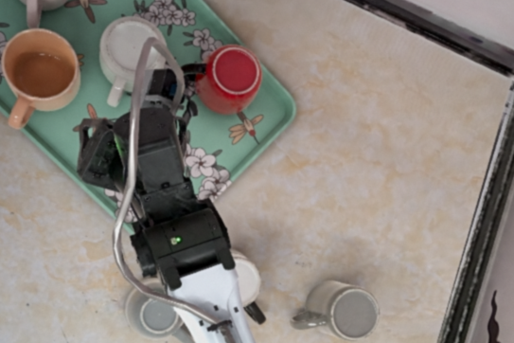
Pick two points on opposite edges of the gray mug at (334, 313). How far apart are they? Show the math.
Physical size: about 7.5 cm
Opposite edges: (330, 335), (342, 283)
Apparent size = sqrt((342 - 330)^2 + (335 - 283)^2) = 53 px
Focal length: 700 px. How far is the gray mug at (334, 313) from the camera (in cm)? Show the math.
Distance = focal length * physical size / apparent size = 700 * 7.5 / 53 = 99.1 cm
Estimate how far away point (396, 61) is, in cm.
111.8
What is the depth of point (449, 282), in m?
1.149
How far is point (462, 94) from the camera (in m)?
1.153
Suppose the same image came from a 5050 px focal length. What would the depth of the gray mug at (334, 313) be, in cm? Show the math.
Distance = focal length * physical size / apparent size = 5050 * 7.5 / 53 = 714.6 cm
